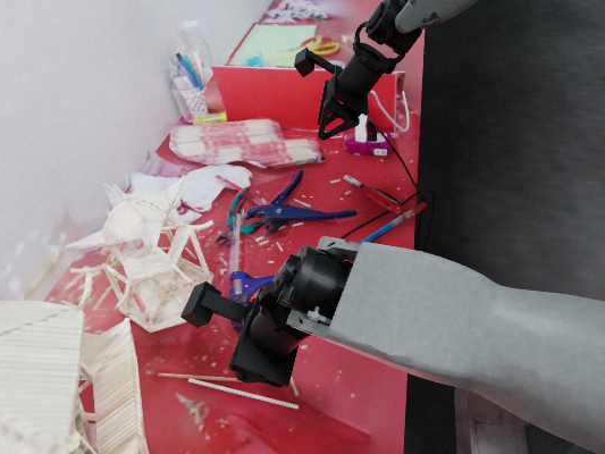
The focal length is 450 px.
**depth of the spot at pixel column 157, row 227**
60.3cm

**depth of the long blue rod located at column 371, row 238**
78.9cm

**depth of the flat white tissue located at column 200, row 195**
91.1cm

**depth of the patterned pen cup located at column 192, row 104**
108.8cm

